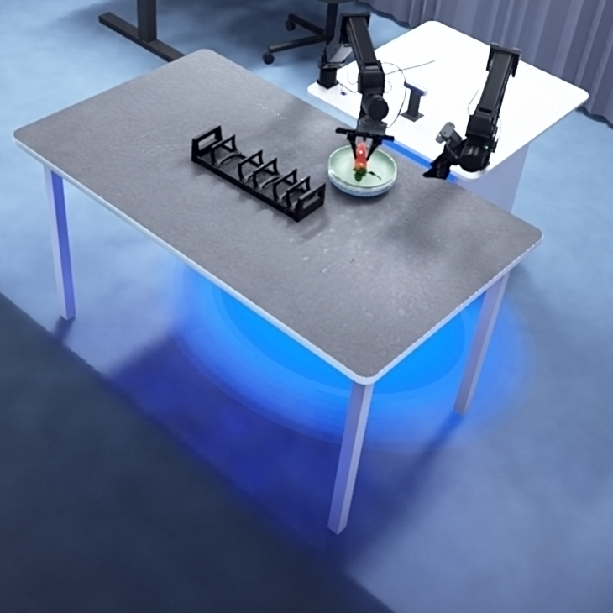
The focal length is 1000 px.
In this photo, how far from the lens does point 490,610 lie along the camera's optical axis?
281.6 cm

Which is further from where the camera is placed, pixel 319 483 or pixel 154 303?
pixel 154 303

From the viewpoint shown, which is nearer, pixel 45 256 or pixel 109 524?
pixel 109 524

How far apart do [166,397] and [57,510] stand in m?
0.527

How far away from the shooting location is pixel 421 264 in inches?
106.23

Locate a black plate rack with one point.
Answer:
(254, 175)

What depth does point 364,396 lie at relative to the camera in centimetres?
253.2

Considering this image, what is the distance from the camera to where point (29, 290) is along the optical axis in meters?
3.585

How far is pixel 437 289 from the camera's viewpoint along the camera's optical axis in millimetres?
2630

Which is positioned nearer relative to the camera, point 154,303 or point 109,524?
point 109,524

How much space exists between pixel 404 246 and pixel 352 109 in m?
0.687

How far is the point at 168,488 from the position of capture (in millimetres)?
3021

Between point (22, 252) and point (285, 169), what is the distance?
1.270 m

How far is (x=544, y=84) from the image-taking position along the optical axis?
3.433 m

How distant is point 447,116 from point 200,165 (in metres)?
0.854

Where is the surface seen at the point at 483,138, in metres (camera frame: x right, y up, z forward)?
(0.471, 0.449, 2.655)

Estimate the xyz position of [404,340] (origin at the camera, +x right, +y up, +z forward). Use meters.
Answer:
(0.243, -0.084, 2.481)

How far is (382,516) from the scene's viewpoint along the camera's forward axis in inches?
118.57
